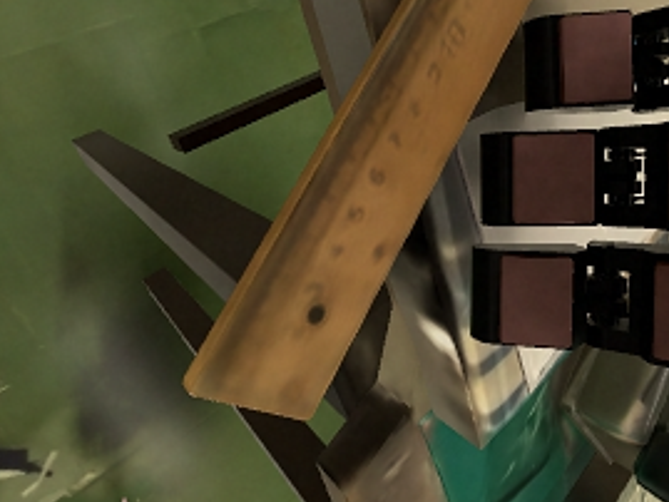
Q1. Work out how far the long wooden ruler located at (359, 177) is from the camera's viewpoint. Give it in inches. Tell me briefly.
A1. From the lens, the long wooden ruler located at (359, 177) is about 4.2 inches away.

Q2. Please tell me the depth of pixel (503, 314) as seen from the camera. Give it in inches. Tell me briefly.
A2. The range from the camera to pixel (503, 314) is 4.9 inches.

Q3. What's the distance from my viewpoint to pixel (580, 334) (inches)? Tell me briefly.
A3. The depth of pixel (580, 334) is 4.9 inches.

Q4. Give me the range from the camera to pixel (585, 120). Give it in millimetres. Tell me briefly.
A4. Along the camera's viewing axis, pixel (585, 120) is 168 millimetres out.

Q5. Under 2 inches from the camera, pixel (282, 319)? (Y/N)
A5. N

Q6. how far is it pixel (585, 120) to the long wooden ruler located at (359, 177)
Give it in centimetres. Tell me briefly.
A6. The 3D distance between pixel (585, 120) and the long wooden ruler located at (359, 177) comes to 11.4 centimetres.

